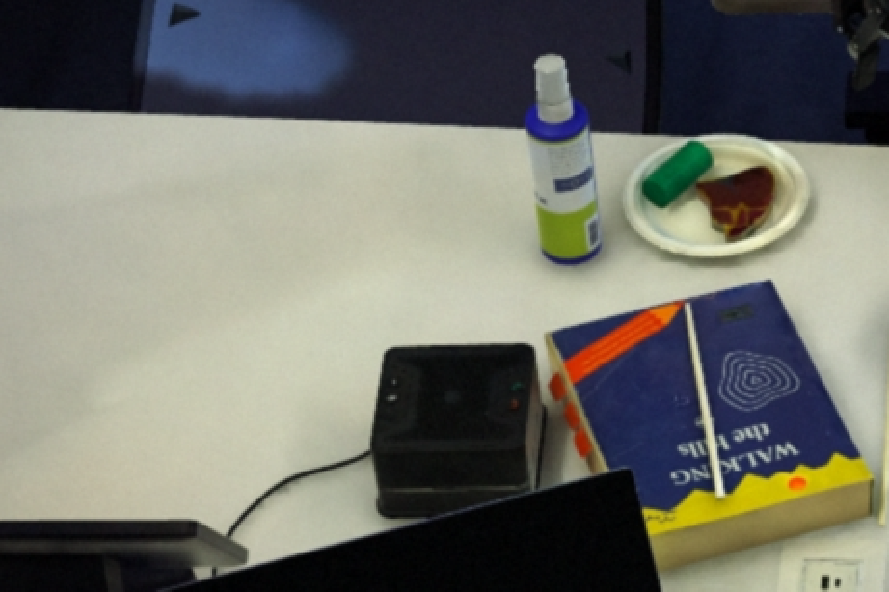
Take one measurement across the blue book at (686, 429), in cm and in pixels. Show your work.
Actual size ≈ 19.3 cm
Opposite edges: (582, 457), (827, 393)
Size in pixels = √((827 − 582)² + (457 − 393)²) = 253 px
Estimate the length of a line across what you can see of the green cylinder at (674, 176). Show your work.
Actual size ≈ 6.6 cm
Opposite edges: (648, 200), (706, 148)
Size in pixels = √((706 − 648)² + (200 − 148)²) = 78 px
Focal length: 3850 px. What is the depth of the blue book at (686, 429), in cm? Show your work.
Depth = focal length × actual size / size in pixels = 3850 × 19.3 / 253 = 293.7 cm
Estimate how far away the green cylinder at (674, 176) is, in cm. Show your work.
Depth = focal length × actual size / size in pixels = 3850 × 6.6 / 78 = 325.8 cm
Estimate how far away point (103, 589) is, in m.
2.753
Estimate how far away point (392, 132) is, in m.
3.272
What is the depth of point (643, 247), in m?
3.135
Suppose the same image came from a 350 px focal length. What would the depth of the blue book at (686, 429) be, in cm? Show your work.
Depth = focal length × actual size / size in pixels = 350 × 19.3 / 253 = 26.7 cm
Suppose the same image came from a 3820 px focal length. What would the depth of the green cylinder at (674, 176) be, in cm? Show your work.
Depth = focal length × actual size / size in pixels = 3820 × 6.6 / 78 = 323.2 cm
